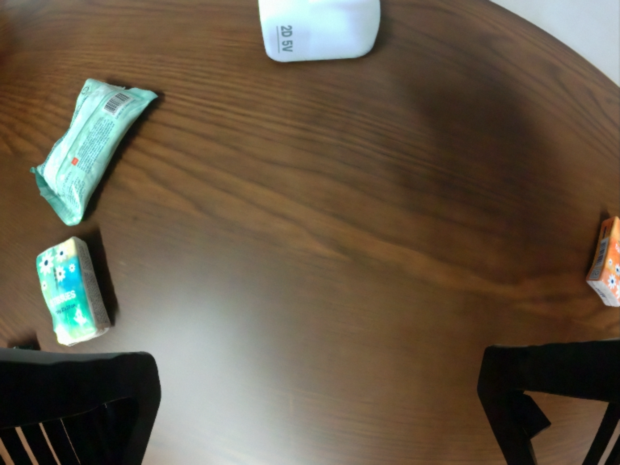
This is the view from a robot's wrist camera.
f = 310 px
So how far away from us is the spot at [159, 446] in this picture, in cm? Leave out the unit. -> 17.8
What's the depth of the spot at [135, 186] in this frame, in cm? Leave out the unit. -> 21.0
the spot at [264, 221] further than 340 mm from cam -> No.
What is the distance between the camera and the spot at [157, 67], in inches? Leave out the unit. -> 9.0
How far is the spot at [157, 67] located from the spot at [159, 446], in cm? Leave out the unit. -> 32.5
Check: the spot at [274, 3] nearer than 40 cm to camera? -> Yes.
